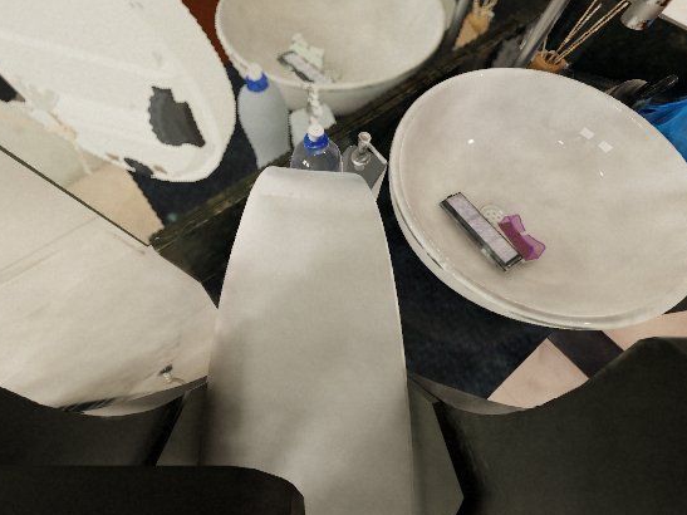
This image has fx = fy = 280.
If we only count the gripper's forward direction, how far is the pleated filter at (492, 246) from the fingertips? I need it in centimetres. Reply in plain English.
Answer:
Roughly 30.8 centimeters ahead of the tips.
If I wanted my jaws lined up with the pleated filter, how far would I slide sideways? I need it in centimetres. Reply in plain English.
Answer:
That's 27.2 centimeters right.
